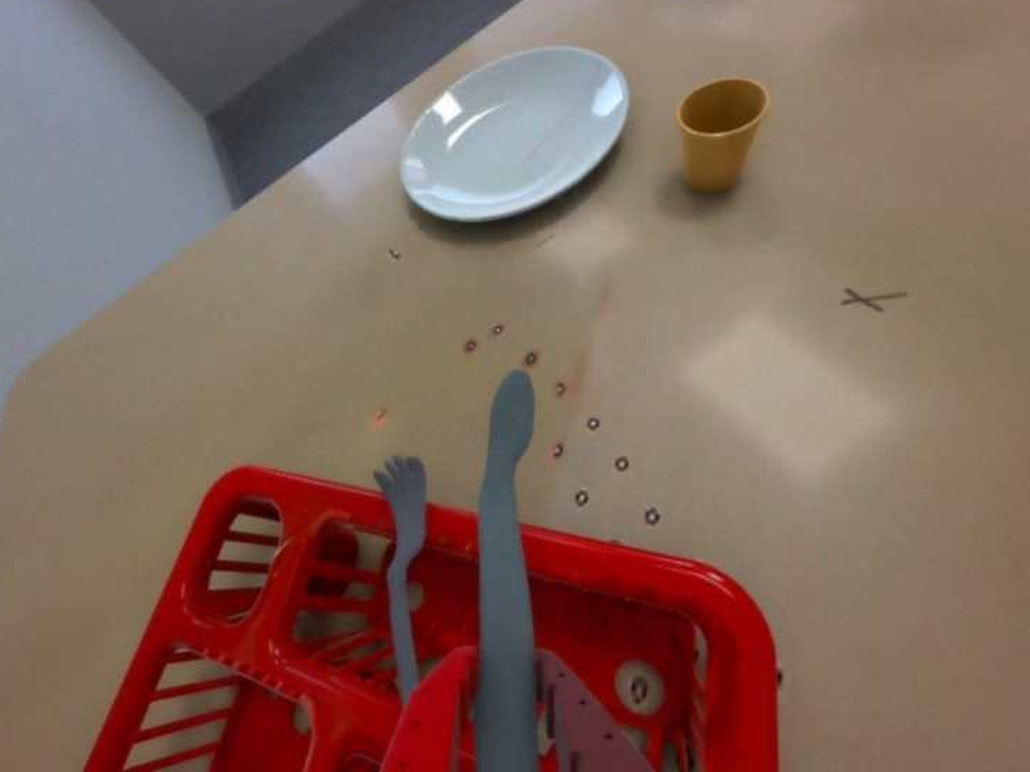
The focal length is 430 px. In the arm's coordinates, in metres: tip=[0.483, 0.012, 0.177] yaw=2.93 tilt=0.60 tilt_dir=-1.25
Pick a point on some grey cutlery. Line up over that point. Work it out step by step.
Grey cutlery: at (408, 514)
Where the gripper would land: (555, 623)
Gap right in the picture ≈ -0.050 m
Gap up in the picture ≈ 0.046 m
Picture right, in the arm's axes = (cos(yaw), sin(yaw)) = (cos(2.93), sin(2.93)) = (-0.978, 0.210)
Picture up, in the arm's axes = (-sin(yaw), cos(yaw)) = (-0.210, -0.978)
Move = gap right × picture right + gap up × picture up = -0.050 × (-0.978, 0.210) + 0.046 × (-0.210, -0.978) = (0.039, -0.055) m
Goal = tip + move = (0.483, 0.012) + (0.039, -0.055) = (0.522, -0.043) m
Length of the move = √(0.039² + (-0.055)²) = 0.067 m
Lined up before moving (within 0.02 m)? 0.067 ≥ 0.02, so no
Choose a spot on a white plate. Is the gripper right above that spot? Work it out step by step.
White plate: at (462, 163)
Where the gripper would land: (555, 623)
Gap right in the picture ≈ -0.059 m
Gap up in the picture ≈ 0.356 m
Picture right, in the arm's axes = (cos(yaw), sin(yaw)) = (cos(2.93), sin(2.93)) = (-0.978, 0.210)
Picture up, in the arm's axes = (-sin(yaw), cos(yaw)) = (-0.210, -0.978)
Move = gap right × picture right + gap up × picture up = -0.059 × (-0.978, 0.210) + 0.356 × (-0.210, -0.978) = (-0.017, -0.361) m
Goal = tip + move = (0.483, 0.012) + (-0.017, -0.361) = (0.466, -0.349) m
Length of the move = √((-0.017)² + (-0.361)²) = 0.361 m
Lined up (within 0.02 m)? 0.361 ≥ 0.02, so no
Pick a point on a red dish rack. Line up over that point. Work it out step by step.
Red dish rack: at (344, 688)
Where the gripper would land: (555, 623)
Gap right in the picture ≈ -0.076 m
Gap up in the picture ≈ -0.021 m
Picture right, in the arm's axes = (cos(yaw), sin(yaw)) = (cos(2.93), sin(2.93)) = (-0.978, 0.210)
Picture up, in the arm's axes = (-sin(yaw), cos(yaw)) = (-0.210, -0.978)
Move = gap right × picture right + gap up × picture up = -0.076 × (-0.978, 0.210) + (-0.021) × (-0.210, -0.978) = (0.079, 0.005) m
Goal = tip + move = (0.483, 0.012) + (0.079, 0.005) = (0.562, 0.017) m
Length of the move = √(0.079² + 0.005²) = 0.079 m
Lined up before moving (within 0.02 m)? 0.079 ≥ 0.02, so no
